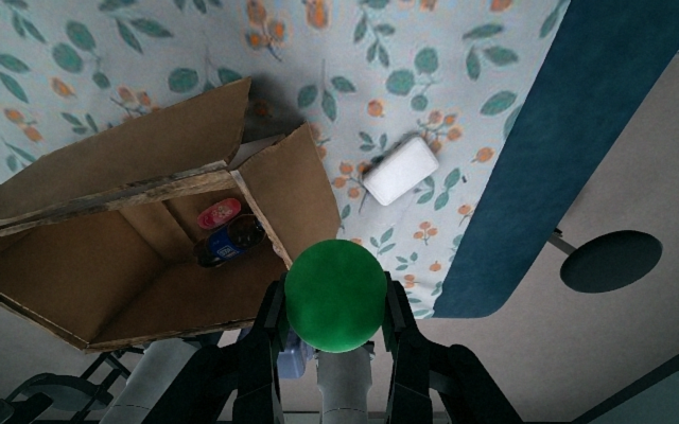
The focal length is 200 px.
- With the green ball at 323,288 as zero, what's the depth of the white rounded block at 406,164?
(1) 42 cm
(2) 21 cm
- 2
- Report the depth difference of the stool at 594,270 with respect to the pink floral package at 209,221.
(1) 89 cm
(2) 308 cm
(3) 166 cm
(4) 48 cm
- 4
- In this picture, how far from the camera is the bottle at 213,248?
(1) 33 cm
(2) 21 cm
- 1
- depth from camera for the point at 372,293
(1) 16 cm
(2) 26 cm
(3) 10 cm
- 3
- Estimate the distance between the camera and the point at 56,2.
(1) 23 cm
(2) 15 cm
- 1
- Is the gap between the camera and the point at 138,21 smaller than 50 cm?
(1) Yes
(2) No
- 1
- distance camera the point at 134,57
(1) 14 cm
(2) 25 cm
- 2
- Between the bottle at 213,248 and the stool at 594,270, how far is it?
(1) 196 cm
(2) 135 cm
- 2
